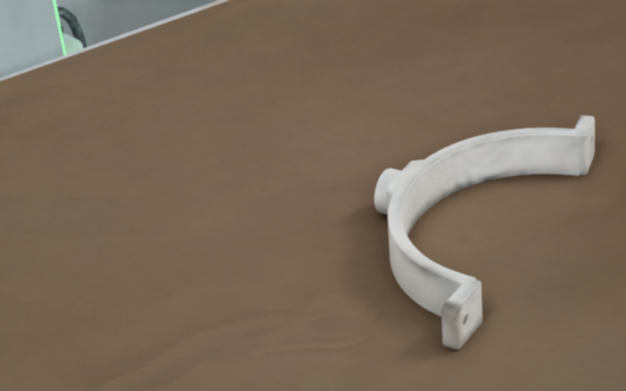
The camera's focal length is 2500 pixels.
Q1. How far do you reckon the surface at 271,182 is from the surface at 579,358 in centimeters? Just the number.
A1. 18.5

Q2. Distance from the surface at 166,159 to the surface at 560,68 in centimeters? Just the number.
A2. 19.1

Q3. Tell which is farther away: the surface at 24,19 or the surface at 271,182.
A3. surface at 24,19

Q4. what's the real distance the surface at 566,195 to the surface at 24,19
Measure in centimeters. Just the number.
A4. 34.9

Q5. The surface at 166,159 is how far from the camera in centimeters? Just the number.
A5. 111.4

Q6. Could you estimate how far the surface at 579,358 is from the camera in centimeters? Just the number.
A6. 97.1

